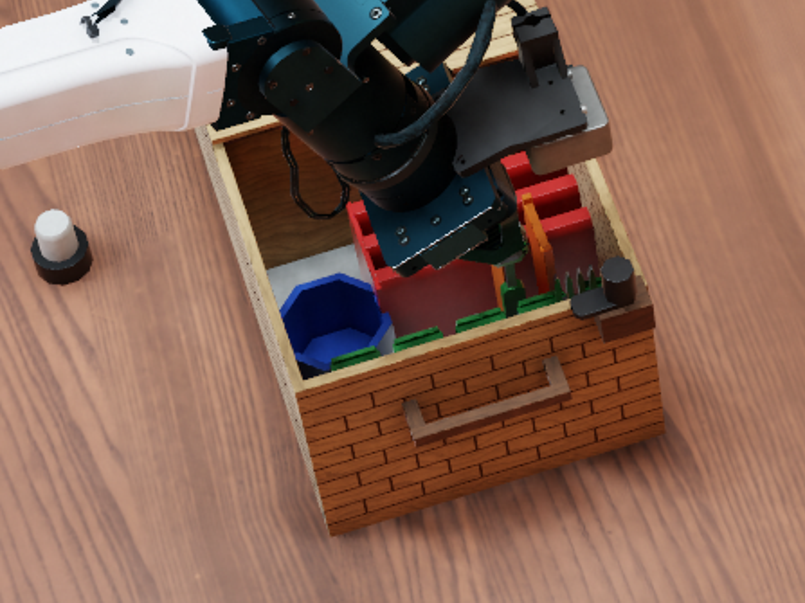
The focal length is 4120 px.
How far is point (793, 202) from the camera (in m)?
2.30
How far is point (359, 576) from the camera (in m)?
2.17
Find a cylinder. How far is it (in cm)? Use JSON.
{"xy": [65, 249], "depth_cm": 228.9}
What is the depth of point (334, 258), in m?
2.29
